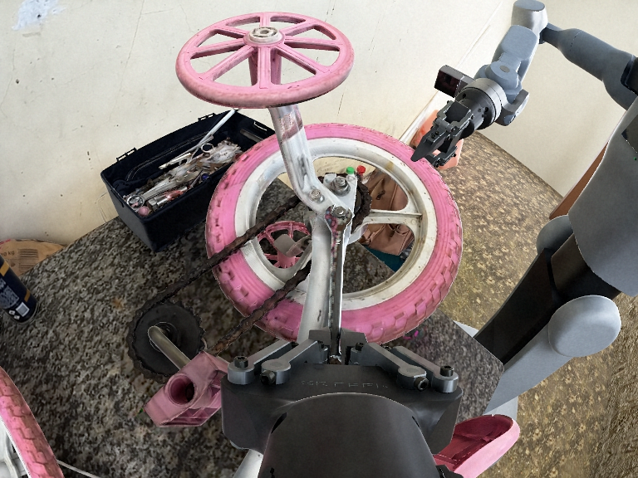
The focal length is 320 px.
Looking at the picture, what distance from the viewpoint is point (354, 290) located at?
518 millimetres

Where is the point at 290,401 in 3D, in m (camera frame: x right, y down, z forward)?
(-0.009, 0.054, 0.097)

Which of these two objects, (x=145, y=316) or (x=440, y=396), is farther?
(x=145, y=316)

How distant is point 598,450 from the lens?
3.276ft

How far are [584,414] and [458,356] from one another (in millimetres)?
1593

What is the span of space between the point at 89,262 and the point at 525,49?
0.875 metres

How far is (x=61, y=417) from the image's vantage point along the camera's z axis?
28.2 centimetres

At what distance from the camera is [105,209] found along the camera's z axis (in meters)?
0.718

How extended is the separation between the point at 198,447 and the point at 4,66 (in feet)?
2.256

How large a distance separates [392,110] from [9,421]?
182.2 centimetres

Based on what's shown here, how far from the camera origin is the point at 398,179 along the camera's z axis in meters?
0.367

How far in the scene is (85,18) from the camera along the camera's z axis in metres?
0.385

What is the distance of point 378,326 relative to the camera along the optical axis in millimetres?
273

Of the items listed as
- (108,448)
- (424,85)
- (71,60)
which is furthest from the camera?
(424,85)

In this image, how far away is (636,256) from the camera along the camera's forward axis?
314mm

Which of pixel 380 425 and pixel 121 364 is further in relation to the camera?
pixel 121 364

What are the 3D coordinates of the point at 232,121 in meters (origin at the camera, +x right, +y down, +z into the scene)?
(-0.183, -0.248, 0.634)
